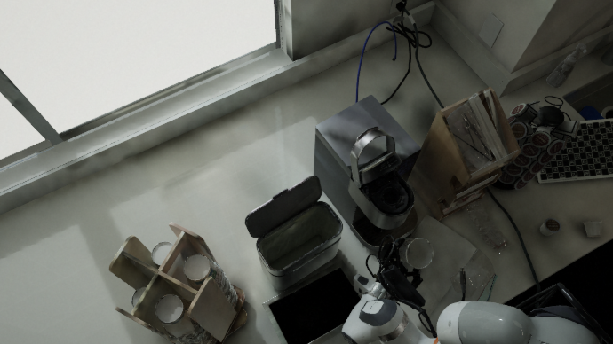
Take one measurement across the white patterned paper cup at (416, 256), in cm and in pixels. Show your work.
True size ≈ 9.3 cm
Edge pixels: (416, 238), (416, 268)
Size in the image = 268 − 238 = 30 px
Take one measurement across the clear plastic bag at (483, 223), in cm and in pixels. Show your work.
True size ≈ 17.4 cm
Edge pixels: (469, 203), (503, 250)
Size in the image = √((503 − 469)² + (250 − 203)²) = 58 px
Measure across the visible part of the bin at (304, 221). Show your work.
True size ≈ 24.6 cm
Edge pixels: (257, 253), (334, 212)
Size in the image = √((334 − 257)² + (253 − 212)²) = 87 px
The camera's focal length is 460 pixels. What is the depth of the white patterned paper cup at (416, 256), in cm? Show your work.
Distance = focal length × true size / size in the image = 460 × 9.3 / 30 = 142.6 cm
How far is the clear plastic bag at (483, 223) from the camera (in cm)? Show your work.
Distance = focal length × true size / size in the image = 460 × 17.4 / 58 = 138.0 cm
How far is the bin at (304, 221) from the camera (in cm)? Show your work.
Distance = focal length × true size / size in the image = 460 × 24.6 / 87 = 130.1 cm
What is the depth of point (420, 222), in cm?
148.4
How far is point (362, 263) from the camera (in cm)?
143.8
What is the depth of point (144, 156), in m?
1.663
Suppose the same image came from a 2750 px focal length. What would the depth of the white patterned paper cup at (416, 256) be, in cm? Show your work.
Distance = focal length × true size / size in the image = 2750 × 9.3 / 30 = 852.5 cm
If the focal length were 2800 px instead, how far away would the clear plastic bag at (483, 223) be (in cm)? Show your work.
Distance = focal length × true size / size in the image = 2800 × 17.4 / 58 = 840.0 cm
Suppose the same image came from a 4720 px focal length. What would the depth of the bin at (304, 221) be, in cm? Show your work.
Distance = focal length × true size / size in the image = 4720 × 24.6 / 87 = 1334.6 cm
